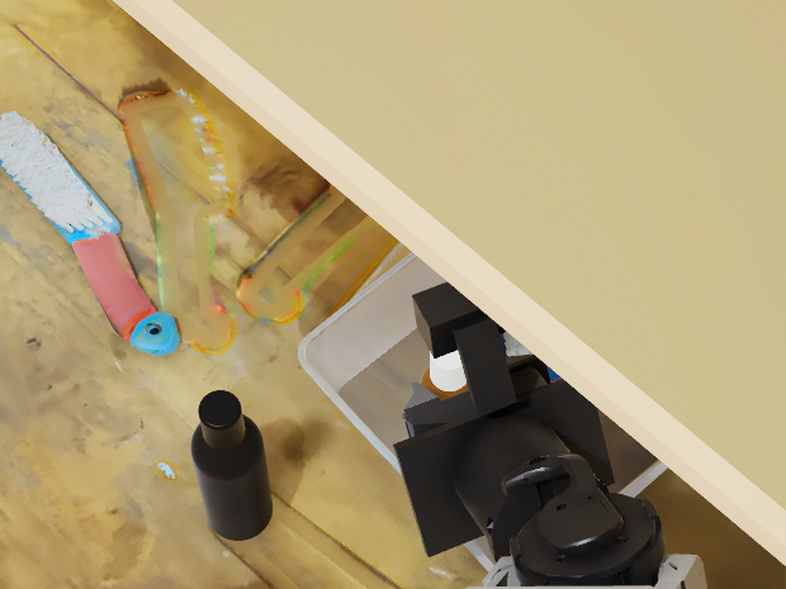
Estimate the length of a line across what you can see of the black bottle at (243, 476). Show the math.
True span ≈ 3.5 cm
Endpoints: (199, 486), (267, 472)
Span in the image = √((267 - 199)² + (486 - 472)²) = 69 px
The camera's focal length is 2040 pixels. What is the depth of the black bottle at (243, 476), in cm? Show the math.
Distance = focal length × true span / span in the image = 2040 × 3.5 / 69 = 103.5 cm
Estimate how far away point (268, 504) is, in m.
1.094
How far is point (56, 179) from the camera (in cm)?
117.1
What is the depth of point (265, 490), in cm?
107.3
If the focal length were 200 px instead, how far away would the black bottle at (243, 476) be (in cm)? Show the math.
Distance = focal length × true span / span in the image = 200 × 3.5 / 69 = 10.1 cm
